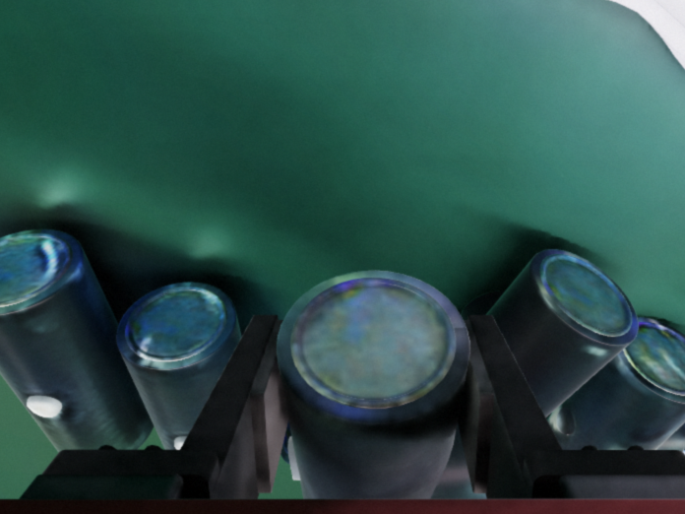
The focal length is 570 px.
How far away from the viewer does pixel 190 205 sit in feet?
0.78

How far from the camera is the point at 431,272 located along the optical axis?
10.07 inches

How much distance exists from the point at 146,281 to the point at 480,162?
0.526ft

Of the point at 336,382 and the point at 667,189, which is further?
the point at 667,189

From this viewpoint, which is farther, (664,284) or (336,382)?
(664,284)

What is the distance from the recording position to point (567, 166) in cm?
21.4

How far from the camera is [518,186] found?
221 millimetres

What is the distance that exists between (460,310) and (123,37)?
7.09 inches

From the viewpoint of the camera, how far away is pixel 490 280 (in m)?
0.26

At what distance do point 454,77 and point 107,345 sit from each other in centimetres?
17.6

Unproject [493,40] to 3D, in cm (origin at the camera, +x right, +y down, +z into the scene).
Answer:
(5.0, -7.1, 18.4)

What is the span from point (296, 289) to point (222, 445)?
0.16m

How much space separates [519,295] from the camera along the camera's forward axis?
0.21 meters

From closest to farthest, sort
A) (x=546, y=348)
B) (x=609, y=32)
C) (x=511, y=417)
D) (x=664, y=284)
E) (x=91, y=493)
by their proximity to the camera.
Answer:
(x=91, y=493) → (x=511, y=417) → (x=609, y=32) → (x=546, y=348) → (x=664, y=284)

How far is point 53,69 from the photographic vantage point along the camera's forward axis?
0.662 ft

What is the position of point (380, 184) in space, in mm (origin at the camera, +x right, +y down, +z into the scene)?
(15, -29, 225)

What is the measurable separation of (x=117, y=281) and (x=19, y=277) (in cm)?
5.5

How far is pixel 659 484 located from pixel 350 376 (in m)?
0.07

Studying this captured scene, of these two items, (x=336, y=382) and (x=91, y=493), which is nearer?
(x=91, y=493)

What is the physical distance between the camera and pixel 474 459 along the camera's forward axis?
0.419 feet

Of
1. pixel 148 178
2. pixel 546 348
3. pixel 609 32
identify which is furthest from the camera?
pixel 148 178

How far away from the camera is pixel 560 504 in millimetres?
80

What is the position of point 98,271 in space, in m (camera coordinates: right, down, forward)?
(-0.110, 0.006, 0.268)
